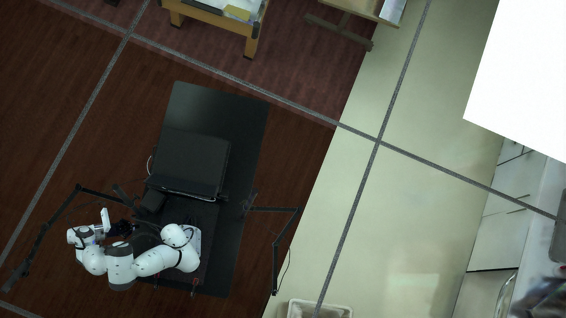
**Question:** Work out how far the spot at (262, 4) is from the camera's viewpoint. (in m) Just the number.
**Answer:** 3.34

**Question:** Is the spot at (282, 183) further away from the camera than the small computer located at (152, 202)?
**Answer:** Yes.

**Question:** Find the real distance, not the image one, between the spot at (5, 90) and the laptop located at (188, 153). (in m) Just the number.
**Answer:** 1.83

